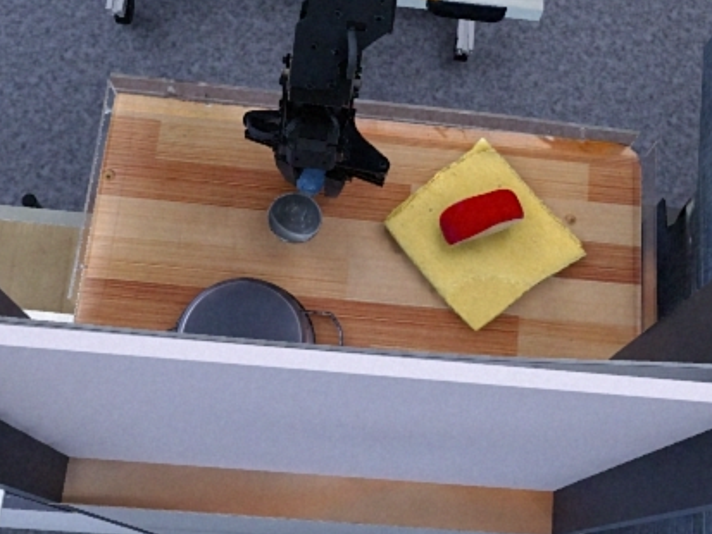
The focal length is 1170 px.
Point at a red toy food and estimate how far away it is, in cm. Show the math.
Position in the image: (490, 214)
Edges: (441, 228), (520, 202)
Apparent size = √((520 − 441)² + (228 − 202)²) = 83 px
Real size ≈ 6.0 cm
Distance from the camera = focal length × real size / apparent size = 1170 × 6.0 / 83 = 84.6 cm
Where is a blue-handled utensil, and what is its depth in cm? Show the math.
Position in the image: (290, 221)
Edges: (270, 204), (320, 207)
Apparent size = √((320 − 270)² + (207 − 204)²) = 50 px
Real size ≈ 3.4 cm
Distance from the camera = focal length × real size / apparent size = 1170 × 3.4 / 50 = 79.6 cm
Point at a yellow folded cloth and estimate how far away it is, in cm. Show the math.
Position in the image: (511, 257)
Edges: (433, 177), (527, 289)
Apparent size = √((527 − 433)² + (289 − 177)²) = 146 px
Real size ≈ 10.7 cm
Distance from the camera = focal length × real size / apparent size = 1170 × 10.7 / 146 = 85.7 cm
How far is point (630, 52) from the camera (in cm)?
160.9
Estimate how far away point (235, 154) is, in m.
0.855
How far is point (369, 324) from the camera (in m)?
0.825
